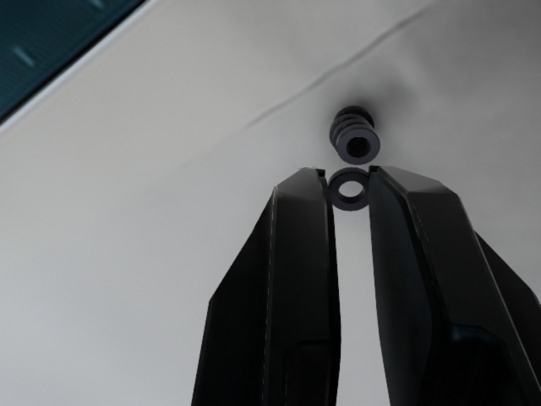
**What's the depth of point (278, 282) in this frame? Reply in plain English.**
I'd say 2.5 inches.

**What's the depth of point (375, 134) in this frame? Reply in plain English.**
I'd say 4.7 inches.

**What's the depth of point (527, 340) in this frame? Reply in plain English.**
I'd say 2.5 inches.

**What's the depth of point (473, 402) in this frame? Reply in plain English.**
I'd say 2.4 inches.

